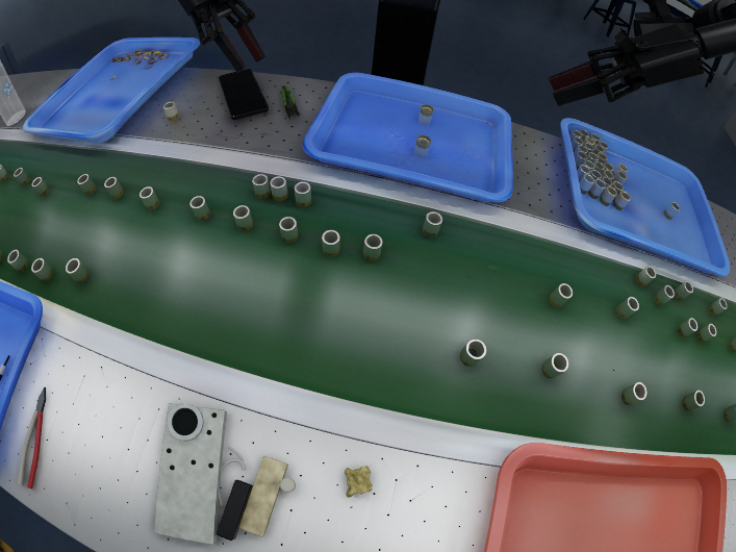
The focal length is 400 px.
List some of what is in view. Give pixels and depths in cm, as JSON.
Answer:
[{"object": "cutters", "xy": [36, 417], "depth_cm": 36.3}, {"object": "block", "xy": [249, 516], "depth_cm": 34.6}, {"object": "blue tray", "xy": [685, 231], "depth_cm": 62.7}, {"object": "plate", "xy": [183, 517], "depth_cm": 33.3}]

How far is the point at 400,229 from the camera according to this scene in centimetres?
56.7

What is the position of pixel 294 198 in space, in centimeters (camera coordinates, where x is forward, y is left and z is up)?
(58.1, 10.9, 11.5)

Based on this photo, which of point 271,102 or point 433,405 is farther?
point 271,102

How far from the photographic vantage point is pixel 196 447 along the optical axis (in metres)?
0.37

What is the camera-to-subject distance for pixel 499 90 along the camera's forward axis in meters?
2.08

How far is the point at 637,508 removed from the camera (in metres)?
0.37

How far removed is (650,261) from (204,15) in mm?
852

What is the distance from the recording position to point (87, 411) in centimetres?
38.4

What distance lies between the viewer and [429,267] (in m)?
0.54

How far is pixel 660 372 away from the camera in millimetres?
486

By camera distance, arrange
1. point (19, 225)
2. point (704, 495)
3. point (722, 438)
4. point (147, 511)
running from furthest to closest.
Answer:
point (19, 225)
point (722, 438)
point (704, 495)
point (147, 511)

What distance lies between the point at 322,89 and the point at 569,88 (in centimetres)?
46.1

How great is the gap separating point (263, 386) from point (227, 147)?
0.41 metres

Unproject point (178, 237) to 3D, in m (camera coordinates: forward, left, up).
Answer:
(0.534, 0.274, 0.056)

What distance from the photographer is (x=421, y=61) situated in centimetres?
101.7

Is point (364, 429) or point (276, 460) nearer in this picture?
point (276, 460)

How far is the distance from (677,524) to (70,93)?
1.40 metres
